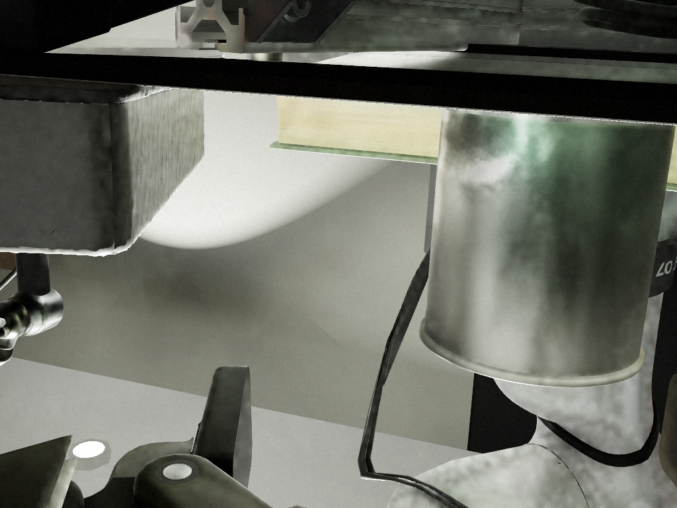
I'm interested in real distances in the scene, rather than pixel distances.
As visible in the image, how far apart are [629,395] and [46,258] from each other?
38.6 cm

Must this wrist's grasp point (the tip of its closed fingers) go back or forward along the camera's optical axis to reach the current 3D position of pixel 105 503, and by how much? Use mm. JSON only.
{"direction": "back", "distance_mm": 59}

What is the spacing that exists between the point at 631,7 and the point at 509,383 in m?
0.285

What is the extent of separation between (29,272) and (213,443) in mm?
410

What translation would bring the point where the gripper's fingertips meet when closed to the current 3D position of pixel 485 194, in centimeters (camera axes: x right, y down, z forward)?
(1.2, -4.4, 2.0)

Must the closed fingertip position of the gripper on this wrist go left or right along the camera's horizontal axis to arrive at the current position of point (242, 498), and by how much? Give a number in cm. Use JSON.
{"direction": "left", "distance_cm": 3.7}

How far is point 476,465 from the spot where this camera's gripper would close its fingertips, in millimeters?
394

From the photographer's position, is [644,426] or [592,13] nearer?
[592,13]

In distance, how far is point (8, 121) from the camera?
124 millimetres

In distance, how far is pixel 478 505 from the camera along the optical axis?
20.00 inches

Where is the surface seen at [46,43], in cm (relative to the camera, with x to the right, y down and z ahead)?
(-7.4, -5.3, 19.4)

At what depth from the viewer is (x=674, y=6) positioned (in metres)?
0.278

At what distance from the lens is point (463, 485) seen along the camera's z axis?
20.50 inches

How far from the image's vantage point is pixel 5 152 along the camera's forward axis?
125 millimetres

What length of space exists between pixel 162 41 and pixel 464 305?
177.4 centimetres

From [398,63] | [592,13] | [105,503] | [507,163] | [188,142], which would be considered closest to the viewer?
[105,503]

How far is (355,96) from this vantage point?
0.125 meters

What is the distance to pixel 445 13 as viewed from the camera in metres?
0.441

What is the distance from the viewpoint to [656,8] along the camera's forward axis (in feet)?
0.923

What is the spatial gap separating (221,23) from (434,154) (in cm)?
10.1

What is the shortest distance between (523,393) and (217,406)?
400 mm

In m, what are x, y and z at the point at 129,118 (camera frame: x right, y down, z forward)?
(-0.036, -0.023, 0.132)

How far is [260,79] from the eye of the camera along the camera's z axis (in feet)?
0.425

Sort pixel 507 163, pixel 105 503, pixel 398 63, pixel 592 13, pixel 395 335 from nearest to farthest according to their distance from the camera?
pixel 105 503, pixel 507 163, pixel 592 13, pixel 398 63, pixel 395 335

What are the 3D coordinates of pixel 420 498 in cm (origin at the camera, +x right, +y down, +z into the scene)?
(5.5, 16.4, 51.7)

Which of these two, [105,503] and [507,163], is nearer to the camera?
[105,503]

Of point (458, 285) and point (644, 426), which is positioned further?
point (644, 426)
